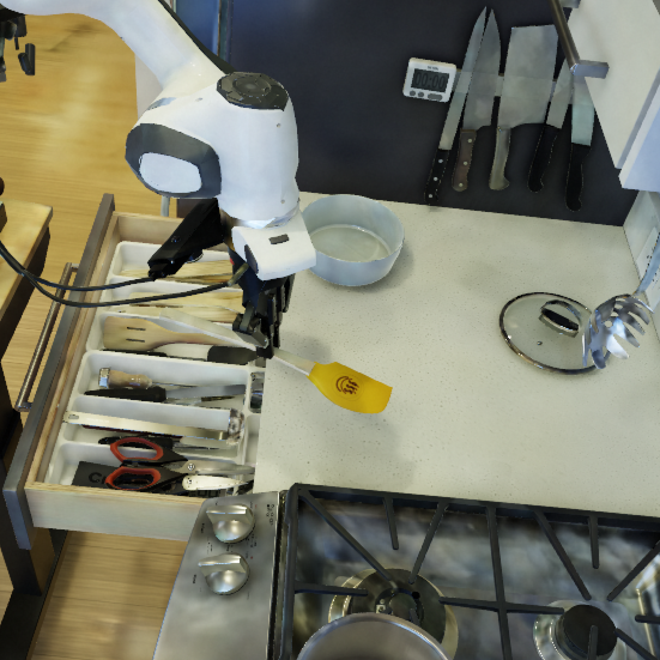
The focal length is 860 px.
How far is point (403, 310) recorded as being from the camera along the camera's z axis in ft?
4.578

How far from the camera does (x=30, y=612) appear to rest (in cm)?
174.0

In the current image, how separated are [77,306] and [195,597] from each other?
0.381 meters

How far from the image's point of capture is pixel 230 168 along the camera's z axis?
0.861 m

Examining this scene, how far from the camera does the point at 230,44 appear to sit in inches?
55.71

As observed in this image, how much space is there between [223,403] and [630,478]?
0.632 metres

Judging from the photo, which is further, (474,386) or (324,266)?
(324,266)

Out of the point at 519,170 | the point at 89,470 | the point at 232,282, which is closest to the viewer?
the point at 232,282

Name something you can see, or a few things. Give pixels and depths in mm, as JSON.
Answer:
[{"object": "round grey container", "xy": [343, 237], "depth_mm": 1494}, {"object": "stovetop", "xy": [298, 489], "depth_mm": 1080}, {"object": "spatula", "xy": [347, 397], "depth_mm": 1057}, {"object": "cleaver", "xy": [530, 46], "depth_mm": 1370}, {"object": "open drawer", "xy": [121, 508], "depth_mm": 1184}]

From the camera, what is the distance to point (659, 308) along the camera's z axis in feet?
4.700

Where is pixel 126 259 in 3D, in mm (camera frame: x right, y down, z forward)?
(-386, -134, 1616)

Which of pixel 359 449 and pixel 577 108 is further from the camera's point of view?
pixel 577 108

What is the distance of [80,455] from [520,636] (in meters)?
0.678

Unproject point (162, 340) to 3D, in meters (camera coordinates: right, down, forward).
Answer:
(-0.285, 0.018, 1.445)

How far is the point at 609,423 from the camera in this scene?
1280mm

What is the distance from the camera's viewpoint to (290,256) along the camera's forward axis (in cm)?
89.1

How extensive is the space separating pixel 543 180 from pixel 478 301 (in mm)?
285

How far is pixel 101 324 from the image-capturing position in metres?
1.472
